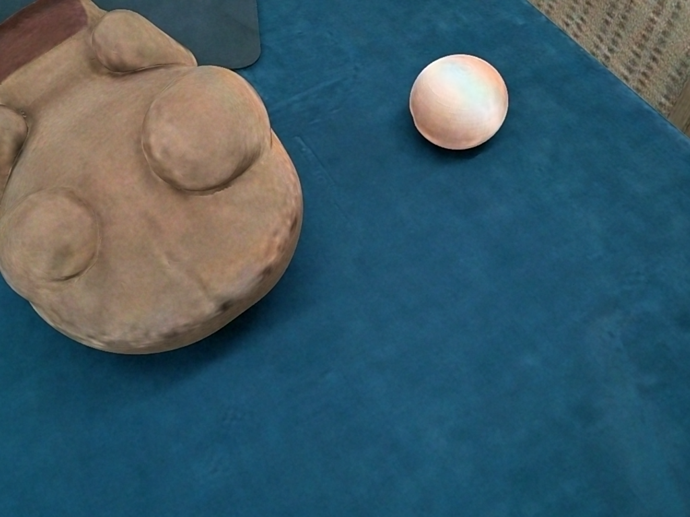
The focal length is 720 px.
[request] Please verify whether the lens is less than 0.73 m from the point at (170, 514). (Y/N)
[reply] Y
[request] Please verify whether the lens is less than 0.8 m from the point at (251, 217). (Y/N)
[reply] Y
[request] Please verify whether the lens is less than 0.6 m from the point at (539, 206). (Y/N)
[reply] Y
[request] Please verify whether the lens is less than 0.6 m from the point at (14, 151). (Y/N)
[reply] Y
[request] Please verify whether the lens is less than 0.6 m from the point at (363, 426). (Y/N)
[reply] Y
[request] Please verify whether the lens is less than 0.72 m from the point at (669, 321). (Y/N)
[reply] Y
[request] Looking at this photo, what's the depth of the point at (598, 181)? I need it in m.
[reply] 0.464
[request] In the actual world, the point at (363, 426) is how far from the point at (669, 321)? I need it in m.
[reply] 0.185
